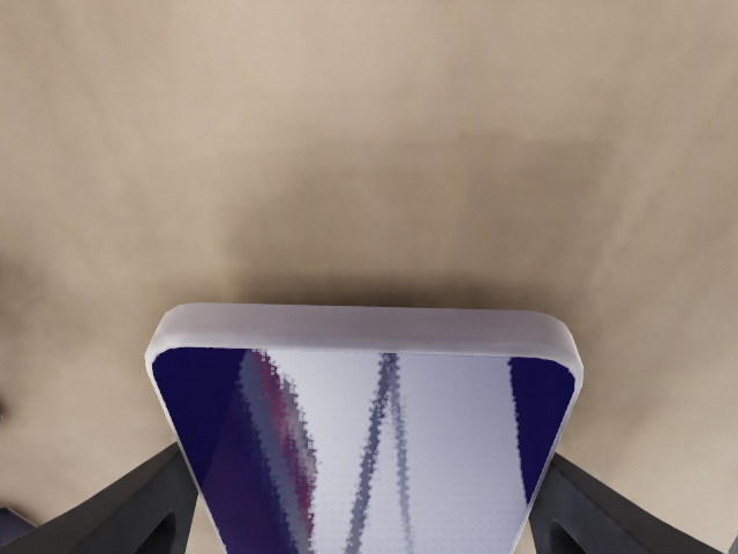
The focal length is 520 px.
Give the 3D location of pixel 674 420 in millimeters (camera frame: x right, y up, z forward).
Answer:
(69, -33, 122)

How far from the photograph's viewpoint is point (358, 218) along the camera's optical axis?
86 mm

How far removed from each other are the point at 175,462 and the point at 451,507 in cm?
5.7

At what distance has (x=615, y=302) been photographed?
98mm

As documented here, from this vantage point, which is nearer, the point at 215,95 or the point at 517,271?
the point at 215,95

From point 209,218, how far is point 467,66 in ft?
0.153

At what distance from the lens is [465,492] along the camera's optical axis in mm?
106

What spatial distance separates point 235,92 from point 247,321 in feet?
0.114

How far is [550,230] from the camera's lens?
0.287ft

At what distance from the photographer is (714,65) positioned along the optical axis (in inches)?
2.68

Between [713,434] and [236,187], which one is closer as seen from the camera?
[236,187]

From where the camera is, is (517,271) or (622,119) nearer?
(622,119)

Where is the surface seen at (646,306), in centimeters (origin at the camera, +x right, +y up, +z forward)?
(5.1, -0.5, 9.8)

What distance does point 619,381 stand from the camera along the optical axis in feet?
0.375

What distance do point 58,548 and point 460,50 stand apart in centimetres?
8.3

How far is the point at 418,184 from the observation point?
0.082 metres

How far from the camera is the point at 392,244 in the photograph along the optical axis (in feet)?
0.296

